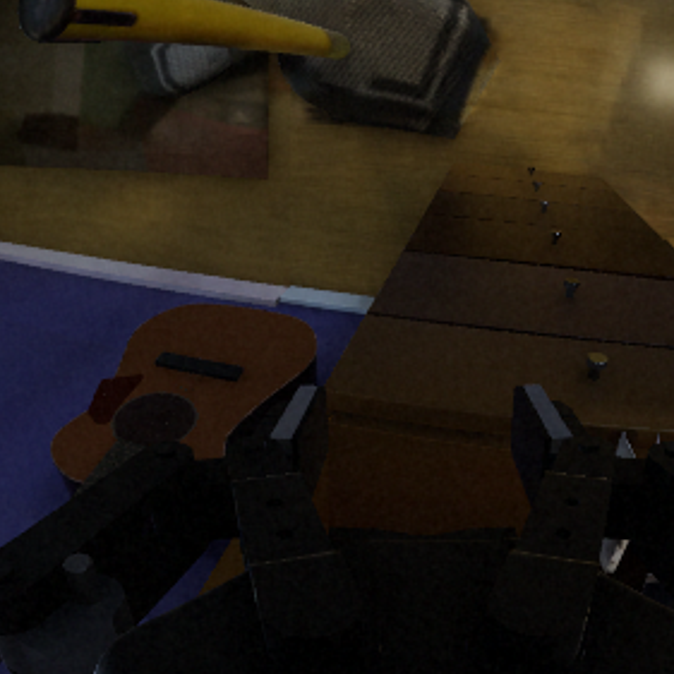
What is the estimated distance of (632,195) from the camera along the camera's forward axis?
119.9 cm

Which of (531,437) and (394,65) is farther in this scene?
(394,65)

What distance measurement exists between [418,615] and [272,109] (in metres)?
1.452

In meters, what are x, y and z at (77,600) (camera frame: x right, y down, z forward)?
(-0.041, 0.043, 0.076)

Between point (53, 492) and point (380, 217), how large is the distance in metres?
1.012

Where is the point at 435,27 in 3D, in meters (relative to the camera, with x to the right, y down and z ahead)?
(0.224, -0.716, 1.129)

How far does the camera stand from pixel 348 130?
4.372 ft

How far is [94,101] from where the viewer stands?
1.492 meters

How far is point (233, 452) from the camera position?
0.375 feet

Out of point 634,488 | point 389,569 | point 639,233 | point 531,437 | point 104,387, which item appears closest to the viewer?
point 389,569

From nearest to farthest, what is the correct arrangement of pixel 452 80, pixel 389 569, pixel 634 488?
1. pixel 389 569
2. pixel 634 488
3. pixel 452 80

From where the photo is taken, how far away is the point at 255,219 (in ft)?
4.970

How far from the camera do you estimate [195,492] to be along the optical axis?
11.0 cm

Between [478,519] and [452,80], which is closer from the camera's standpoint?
[478,519]

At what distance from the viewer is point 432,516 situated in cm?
35.9

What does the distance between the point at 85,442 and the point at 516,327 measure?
1.956 ft

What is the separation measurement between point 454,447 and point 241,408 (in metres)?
0.515

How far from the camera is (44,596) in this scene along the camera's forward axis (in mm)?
71

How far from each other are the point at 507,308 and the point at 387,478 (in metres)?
0.199

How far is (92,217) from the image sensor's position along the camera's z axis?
1.680m

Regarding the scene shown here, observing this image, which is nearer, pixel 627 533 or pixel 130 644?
pixel 130 644

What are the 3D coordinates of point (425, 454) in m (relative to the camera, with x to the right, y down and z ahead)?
(0.054, 0.074, 0.336)

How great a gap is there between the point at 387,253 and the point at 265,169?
0.401 metres
